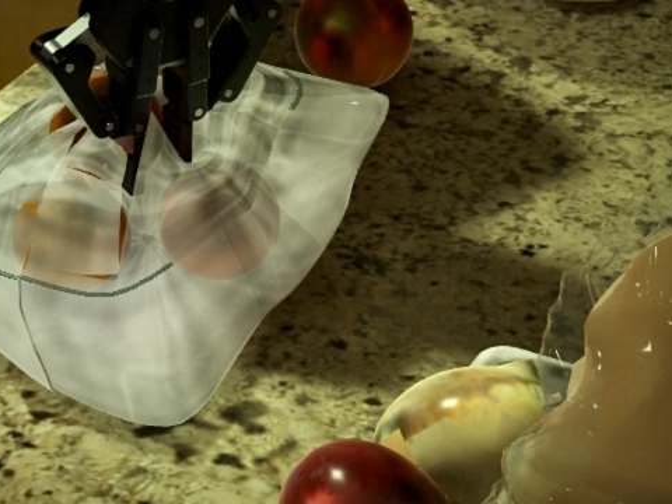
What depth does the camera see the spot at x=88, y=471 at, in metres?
I'd estimate 1.69 m.
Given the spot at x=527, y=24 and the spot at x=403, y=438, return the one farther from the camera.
The spot at x=527, y=24 sits farther back.
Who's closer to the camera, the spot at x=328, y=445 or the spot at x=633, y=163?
The spot at x=328, y=445, it seems.
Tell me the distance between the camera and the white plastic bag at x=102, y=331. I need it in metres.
Depth: 1.74 m.
